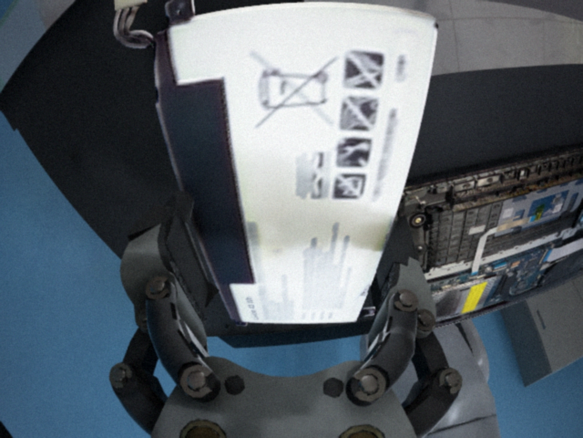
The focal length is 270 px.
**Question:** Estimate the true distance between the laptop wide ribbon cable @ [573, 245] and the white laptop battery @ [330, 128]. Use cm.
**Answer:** About 33.8 cm

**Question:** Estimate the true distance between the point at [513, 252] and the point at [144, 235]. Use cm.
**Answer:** About 30.4 cm

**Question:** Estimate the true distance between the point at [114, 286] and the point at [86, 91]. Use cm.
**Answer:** About 92.3 cm

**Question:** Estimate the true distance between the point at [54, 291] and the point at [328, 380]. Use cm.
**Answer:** About 90.3 cm

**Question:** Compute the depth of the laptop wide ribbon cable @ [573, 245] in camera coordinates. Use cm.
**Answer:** About 19.4 cm

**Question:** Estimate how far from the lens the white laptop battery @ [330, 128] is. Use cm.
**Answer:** About 9.0 cm

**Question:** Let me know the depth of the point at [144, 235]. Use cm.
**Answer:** About 8.5 cm

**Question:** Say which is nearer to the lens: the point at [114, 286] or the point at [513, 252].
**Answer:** The point at [513, 252]

